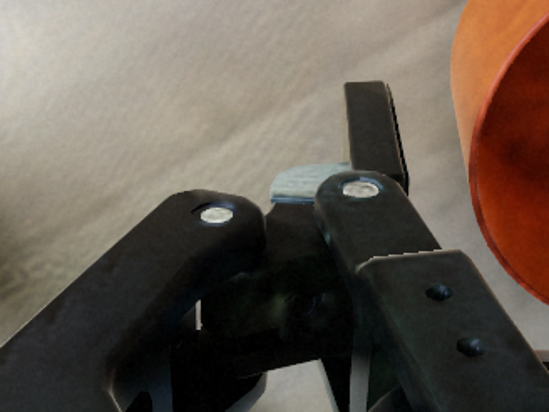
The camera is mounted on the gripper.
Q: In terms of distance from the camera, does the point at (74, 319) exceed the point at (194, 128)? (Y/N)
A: N
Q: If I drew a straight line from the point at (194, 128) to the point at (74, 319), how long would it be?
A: Measured point to point, the point at (194, 128) and the point at (74, 319) are 12.3 cm apart.
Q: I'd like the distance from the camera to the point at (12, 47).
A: The camera sees the point at (12, 47) at a depth of 21.2 cm.
